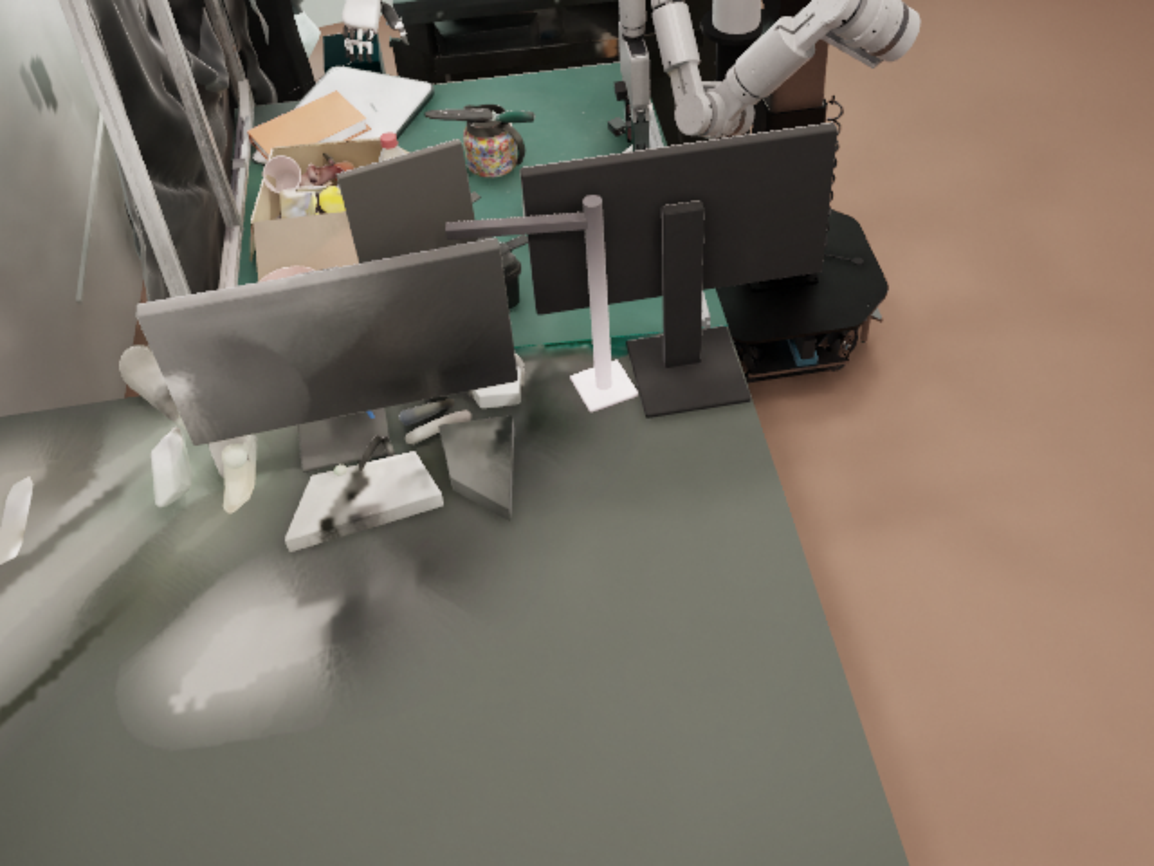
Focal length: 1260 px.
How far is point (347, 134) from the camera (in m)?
2.934
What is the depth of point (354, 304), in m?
2.043
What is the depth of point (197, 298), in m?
1.984
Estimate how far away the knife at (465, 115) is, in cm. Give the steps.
Actual size ≈ 25.4 cm
Opposite edges: (425, 115), (535, 115)
Size in the image = 535 - 425 = 110 px
Distance = focal length × actual size / size in the image = 1260 × 25.4 / 110 = 290.9 cm
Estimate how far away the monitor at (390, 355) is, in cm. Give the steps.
Actual size ≈ 57.7 cm
Opposite edges: (173, 397), (511, 333)
Size in the image = √((511 - 173)² + (397 - 333)²) = 344 px
Distance = focal length × actual size / size in the image = 1260 × 57.7 / 344 = 211.3 cm
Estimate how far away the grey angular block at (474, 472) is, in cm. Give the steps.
Actual size ≈ 11.2 cm
Opposite edges: (449, 476), (512, 467)
Size in the image = √((512 - 449)² + (476 - 467)²) = 64 px
Distance = focal length × actual size / size in the image = 1260 × 11.2 / 64 = 220.5 cm
